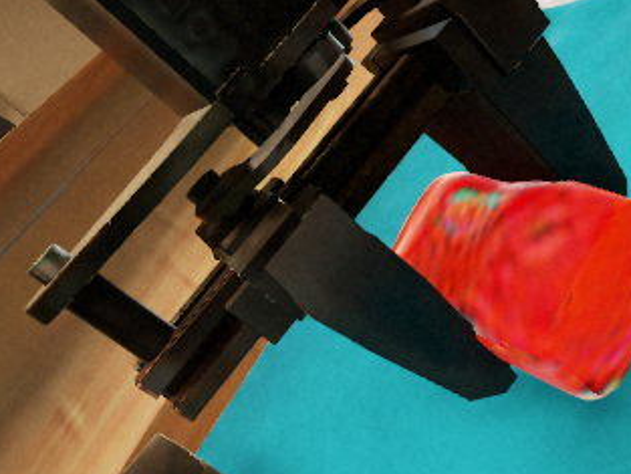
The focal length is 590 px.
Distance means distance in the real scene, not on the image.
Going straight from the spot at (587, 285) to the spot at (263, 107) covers 53 millimetres.
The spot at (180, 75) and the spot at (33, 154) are 184 millimetres apart.
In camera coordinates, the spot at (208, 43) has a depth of 76 millimetres.
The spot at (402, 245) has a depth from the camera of 120 millimetres.
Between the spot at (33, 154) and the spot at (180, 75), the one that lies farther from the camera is the spot at (33, 154).
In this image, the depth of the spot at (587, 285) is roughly 83 millimetres.
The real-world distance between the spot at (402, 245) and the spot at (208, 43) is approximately 61 millimetres.
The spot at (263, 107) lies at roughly 82 millimetres from the camera.
